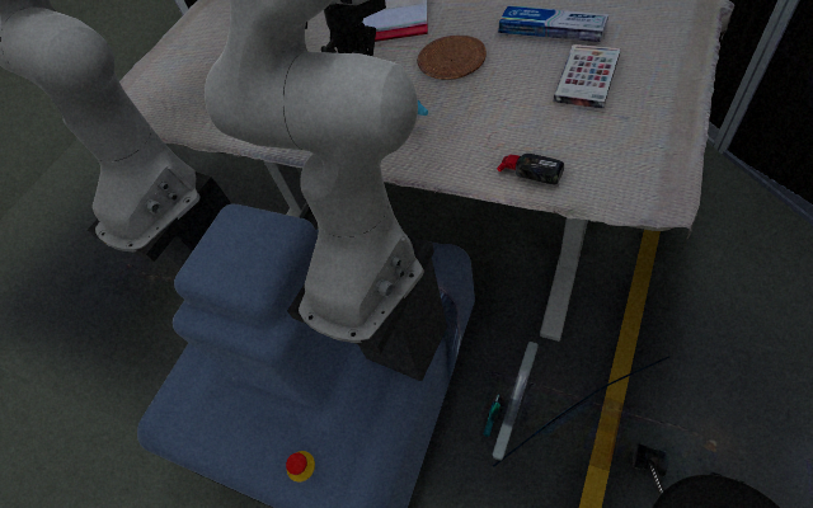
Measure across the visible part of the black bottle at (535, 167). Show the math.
Actual size ≈ 8.1 cm
Opposite edges: (517, 163), (562, 173)
Apparent size = √((562 - 517)² + (173 - 163)²) = 46 px
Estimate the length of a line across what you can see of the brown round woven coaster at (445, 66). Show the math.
Actual size ≈ 15.4 cm
Opposite edges: (418, 57), (484, 57)
Apparent size = 484 - 418 = 66 px
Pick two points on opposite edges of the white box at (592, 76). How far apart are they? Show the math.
Actual size ≈ 9.9 cm
Opposite edges: (564, 68), (610, 82)
Apparent size = √((610 - 564)² + (82 - 68)²) = 48 px
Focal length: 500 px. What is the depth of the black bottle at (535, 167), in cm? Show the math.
Depth = focal length · actual size / apparent size = 500 · 8.1 / 46 = 88.0 cm
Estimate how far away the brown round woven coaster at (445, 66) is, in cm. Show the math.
Depth = focal length · actual size / apparent size = 500 · 15.4 / 66 = 116.7 cm
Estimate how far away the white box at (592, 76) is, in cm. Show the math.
Depth = focal length · actual size / apparent size = 500 · 9.9 / 48 = 103.1 cm
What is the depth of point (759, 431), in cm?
126.1
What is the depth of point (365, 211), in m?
0.677
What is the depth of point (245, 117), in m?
0.557
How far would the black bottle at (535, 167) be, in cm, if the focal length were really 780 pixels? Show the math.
Depth = focal length · actual size / apparent size = 780 · 8.1 / 46 = 137.3 cm
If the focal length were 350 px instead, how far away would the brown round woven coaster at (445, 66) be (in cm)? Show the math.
Depth = focal length · actual size / apparent size = 350 · 15.4 / 66 = 81.7 cm
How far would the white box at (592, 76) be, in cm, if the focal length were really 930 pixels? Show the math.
Depth = focal length · actual size / apparent size = 930 · 9.9 / 48 = 191.8 cm
